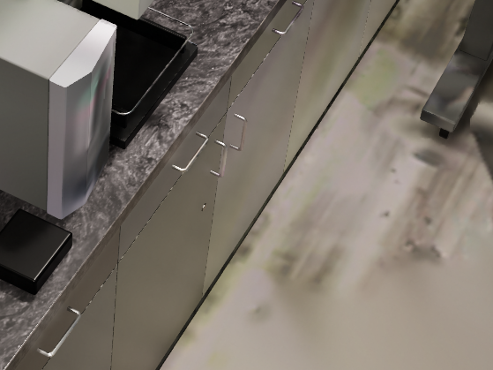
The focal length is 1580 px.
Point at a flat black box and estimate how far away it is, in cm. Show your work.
Position in the image: (20, 249)
Edge pixels: (4, 280), (48, 221)
Size in the image = sqrt((48 - 4)^2 + (280 - 221)^2) = 74 px
Physical size ≈ 12.4 cm
Depth = focal length * physical size / size in the image = 1580 * 12.4 / 74 = 264.8 cm
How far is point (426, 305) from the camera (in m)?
3.711
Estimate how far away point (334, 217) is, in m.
3.851
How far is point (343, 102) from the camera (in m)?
4.114
